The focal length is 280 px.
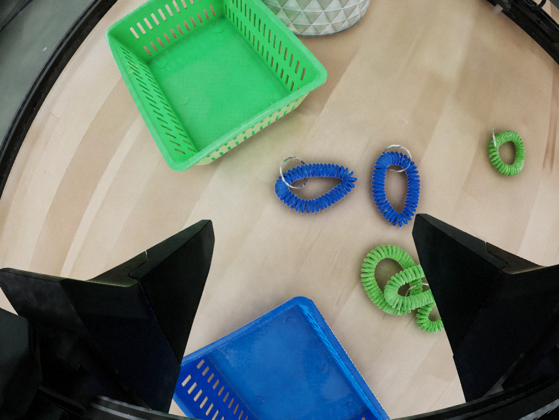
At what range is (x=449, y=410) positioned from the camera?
36 millimetres

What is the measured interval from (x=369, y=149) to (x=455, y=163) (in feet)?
0.27

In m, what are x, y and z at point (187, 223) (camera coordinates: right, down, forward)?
(-0.073, 0.011, 0.217)

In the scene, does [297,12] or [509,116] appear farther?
[509,116]

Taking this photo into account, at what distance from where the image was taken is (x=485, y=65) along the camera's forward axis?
0.22 metres

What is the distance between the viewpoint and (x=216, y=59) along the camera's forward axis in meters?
0.22

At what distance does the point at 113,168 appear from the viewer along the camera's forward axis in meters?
0.22

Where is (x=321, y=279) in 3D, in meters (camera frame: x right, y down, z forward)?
(0.033, 0.053, 0.212)

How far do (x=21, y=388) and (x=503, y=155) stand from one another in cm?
33.6

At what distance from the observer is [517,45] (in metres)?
0.22

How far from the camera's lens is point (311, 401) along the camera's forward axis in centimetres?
20.0

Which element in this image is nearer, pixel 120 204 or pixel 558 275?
pixel 558 275

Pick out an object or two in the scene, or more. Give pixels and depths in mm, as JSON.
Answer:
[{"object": "green ring", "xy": [370, 283], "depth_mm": 200}, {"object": "green bin", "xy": [206, 107], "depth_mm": 219}, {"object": "blue ring", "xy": [378, 183], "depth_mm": 212}, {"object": "blue bin", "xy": [292, 372], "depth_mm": 203}]

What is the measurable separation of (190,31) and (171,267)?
9.46 inches

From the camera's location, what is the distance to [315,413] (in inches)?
7.83

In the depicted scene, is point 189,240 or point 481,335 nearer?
point 481,335

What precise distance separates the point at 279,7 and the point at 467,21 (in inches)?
8.95

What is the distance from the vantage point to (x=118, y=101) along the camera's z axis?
0.744ft
